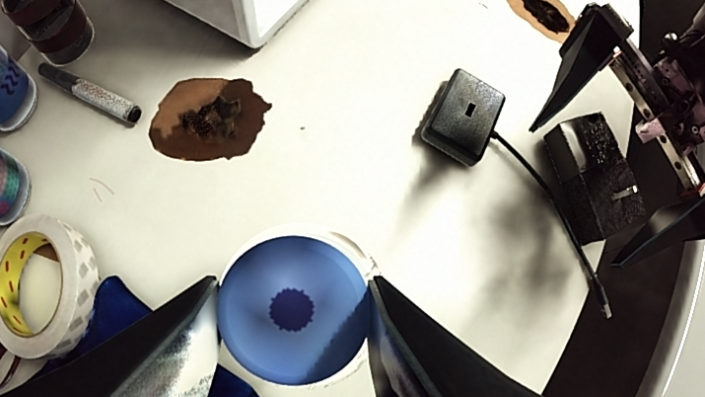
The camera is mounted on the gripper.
Q1. Along the tool's pointing axis, how far past the tip is the bottle located at (x=65, y=39)? Tell me briefly.
A1. Around 0.238 metres to go.

Q2. depth of the black square box located at (x=469, y=115)
Answer in a sentence.
A2. It's about 0.291 metres away.

Q3. Tell me whether the black rectangular block located at (x=577, y=164) is left or right of the end effector. Answer in a sentence.
A3. Pretty sure it's right.

